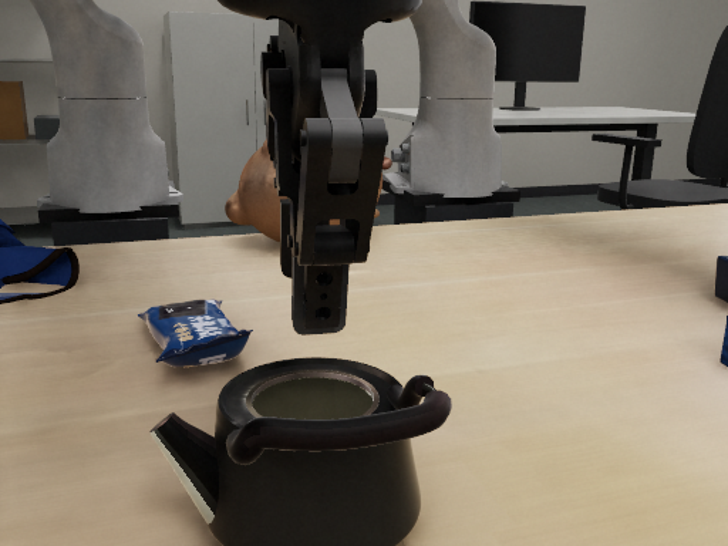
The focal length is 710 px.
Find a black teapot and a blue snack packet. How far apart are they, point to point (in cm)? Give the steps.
Black teapot: at (253, 489), depth ≈ 27.5 cm
Blue snack packet: at (206, 327), depth ≈ 47.4 cm
Offset in the image plane ≈ 7.9 cm
Depth offset = 47.4 - 27.5 = 19.9 cm
Distance = sqrt(offset in the image plane^2 + depth offset^2) = sqrt(7.9^2 + 19.9^2) = 21.4 cm
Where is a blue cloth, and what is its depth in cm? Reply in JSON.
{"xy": [51, 265], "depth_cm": 65.4}
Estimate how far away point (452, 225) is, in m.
0.895
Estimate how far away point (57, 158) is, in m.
0.904
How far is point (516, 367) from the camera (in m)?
0.472
